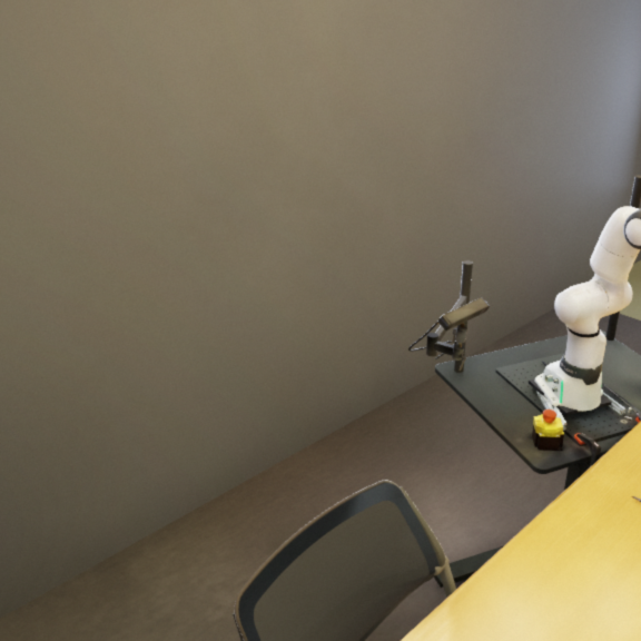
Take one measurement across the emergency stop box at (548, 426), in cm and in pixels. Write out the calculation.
True span ≈ 11.9 cm
Endpoints: (548, 409), (548, 450)
Span in pixels = 450 − 409 = 41 px
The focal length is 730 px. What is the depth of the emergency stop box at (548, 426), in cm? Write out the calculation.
Distance from the camera = focal length × true span / span in pixels = 730 × 11.9 / 41 = 211.9 cm
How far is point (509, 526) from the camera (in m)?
3.10
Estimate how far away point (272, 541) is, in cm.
298.3
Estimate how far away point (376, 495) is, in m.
1.43
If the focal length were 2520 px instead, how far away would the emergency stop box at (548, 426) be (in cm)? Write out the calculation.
Distance from the camera = focal length × true span / span in pixels = 2520 × 11.9 / 41 = 731.4 cm
